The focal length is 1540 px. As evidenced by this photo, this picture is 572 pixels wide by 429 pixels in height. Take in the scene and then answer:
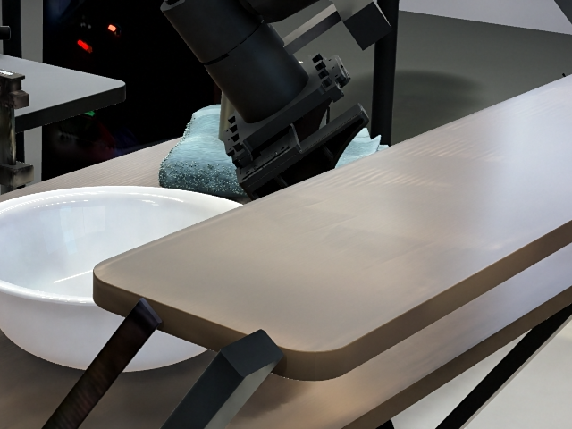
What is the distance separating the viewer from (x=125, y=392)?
90.7 cm

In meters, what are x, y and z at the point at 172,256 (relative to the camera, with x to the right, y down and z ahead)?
(-0.056, 0.021, 0.761)

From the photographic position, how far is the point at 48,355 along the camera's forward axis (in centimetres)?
90.6

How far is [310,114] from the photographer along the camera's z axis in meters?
1.162

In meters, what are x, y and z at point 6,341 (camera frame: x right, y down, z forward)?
(-0.177, 0.081, 0.972)

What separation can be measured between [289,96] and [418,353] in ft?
0.722

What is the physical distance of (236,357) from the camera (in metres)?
0.650

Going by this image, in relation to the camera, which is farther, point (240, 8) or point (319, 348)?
point (240, 8)

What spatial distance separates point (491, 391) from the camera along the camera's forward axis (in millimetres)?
1384

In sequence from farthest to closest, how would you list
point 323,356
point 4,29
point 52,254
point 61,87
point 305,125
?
point 4,29 > point 61,87 > point 305,125 > point 52,254 > point 323,356

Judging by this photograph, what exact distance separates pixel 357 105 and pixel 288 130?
0.058m

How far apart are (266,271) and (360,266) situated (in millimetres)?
48

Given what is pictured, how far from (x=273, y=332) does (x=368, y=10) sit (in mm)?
419

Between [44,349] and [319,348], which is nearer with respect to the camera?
[319,348]

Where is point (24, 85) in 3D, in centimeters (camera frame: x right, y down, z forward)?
(-24.7, -12.2, 145.0)

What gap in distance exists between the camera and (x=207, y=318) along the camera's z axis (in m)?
0.693

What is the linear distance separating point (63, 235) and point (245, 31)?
190 millimetres

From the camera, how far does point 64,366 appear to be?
0.939 meters

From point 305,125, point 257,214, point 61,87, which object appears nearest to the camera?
point 257,214

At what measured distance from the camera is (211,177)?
124.7 centimetres

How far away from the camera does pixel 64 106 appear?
1.397 m

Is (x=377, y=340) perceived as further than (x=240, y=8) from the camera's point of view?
No

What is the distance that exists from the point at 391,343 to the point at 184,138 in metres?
0.655
